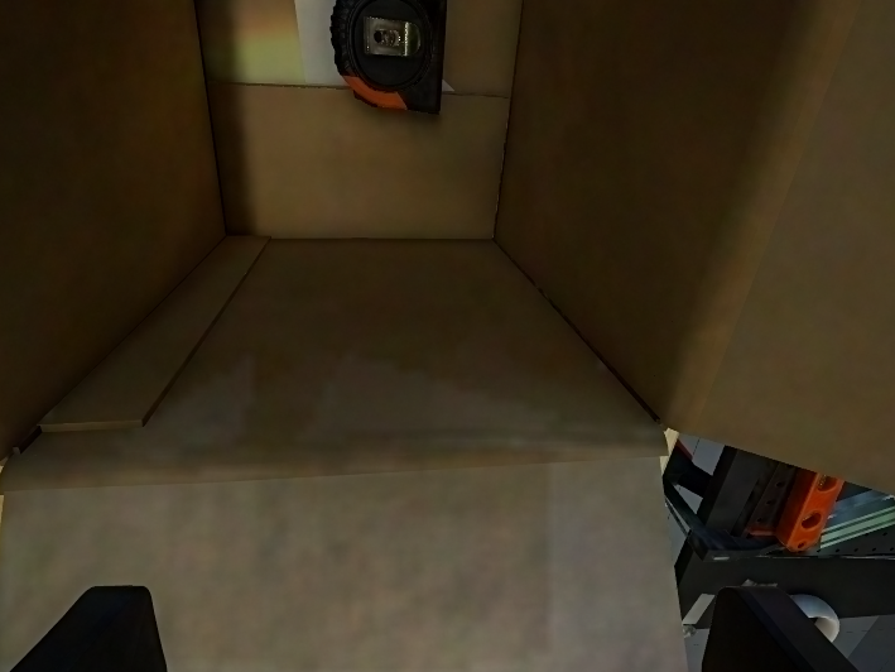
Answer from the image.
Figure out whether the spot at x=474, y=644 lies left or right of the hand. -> Right
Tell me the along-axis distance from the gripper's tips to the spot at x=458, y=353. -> 130mm
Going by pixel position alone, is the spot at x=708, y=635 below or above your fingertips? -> Below
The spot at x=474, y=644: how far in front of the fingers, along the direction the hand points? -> 40mm
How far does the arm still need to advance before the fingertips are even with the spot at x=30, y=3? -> 107mm
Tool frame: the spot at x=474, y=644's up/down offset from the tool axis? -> Down: 61mm
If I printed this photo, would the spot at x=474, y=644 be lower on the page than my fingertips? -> Yes
